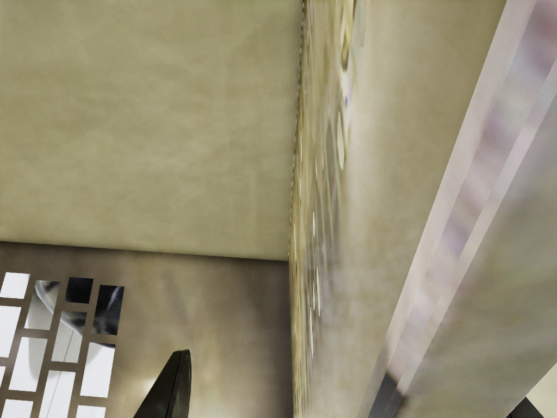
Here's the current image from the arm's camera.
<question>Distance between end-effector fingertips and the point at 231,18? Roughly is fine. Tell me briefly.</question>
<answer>Around 14 centimeters to the point at 231,18.</answer>
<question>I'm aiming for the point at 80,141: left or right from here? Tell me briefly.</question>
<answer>Left!</answer>
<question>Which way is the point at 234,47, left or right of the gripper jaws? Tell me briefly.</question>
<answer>left</answer>
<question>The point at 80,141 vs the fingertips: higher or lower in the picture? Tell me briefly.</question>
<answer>In the picture, the point at 80,141 appears higher than the fingertips.</answer>
